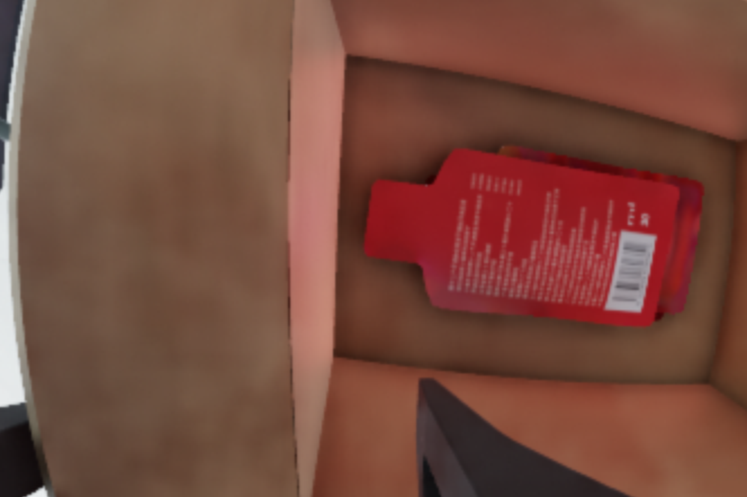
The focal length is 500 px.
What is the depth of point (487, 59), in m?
0.193
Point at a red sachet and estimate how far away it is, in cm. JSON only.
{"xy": [498, 228], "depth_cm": 20.0}
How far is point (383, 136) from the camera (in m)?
0.222
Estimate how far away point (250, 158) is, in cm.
8.3
